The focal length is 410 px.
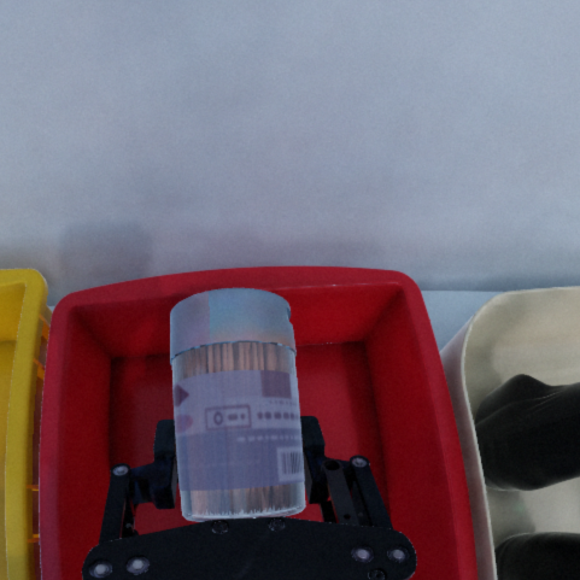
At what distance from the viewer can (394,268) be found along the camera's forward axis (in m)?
0.266

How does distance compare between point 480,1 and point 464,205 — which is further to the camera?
point 464,205

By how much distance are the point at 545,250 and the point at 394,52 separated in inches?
7.72

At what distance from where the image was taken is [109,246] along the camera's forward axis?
0.212m

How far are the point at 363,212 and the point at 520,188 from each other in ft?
0.296

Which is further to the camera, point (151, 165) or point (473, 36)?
point (151, 165)

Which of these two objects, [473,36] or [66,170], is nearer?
[473,36]

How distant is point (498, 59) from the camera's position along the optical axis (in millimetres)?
131

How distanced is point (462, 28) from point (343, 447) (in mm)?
212

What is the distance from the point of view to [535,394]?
0.626 feet

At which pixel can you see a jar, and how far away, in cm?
(235, 453), 12.3 cm

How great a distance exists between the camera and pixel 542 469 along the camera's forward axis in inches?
6.63

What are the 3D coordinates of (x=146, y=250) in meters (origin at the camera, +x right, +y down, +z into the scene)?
(-0.079, -0.024, 0.221)

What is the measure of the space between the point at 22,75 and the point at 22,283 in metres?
0.107

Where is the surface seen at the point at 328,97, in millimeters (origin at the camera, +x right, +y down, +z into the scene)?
(16, -75, 148)

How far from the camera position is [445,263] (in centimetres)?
26.5

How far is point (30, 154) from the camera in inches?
5.75

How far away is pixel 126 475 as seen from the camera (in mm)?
118
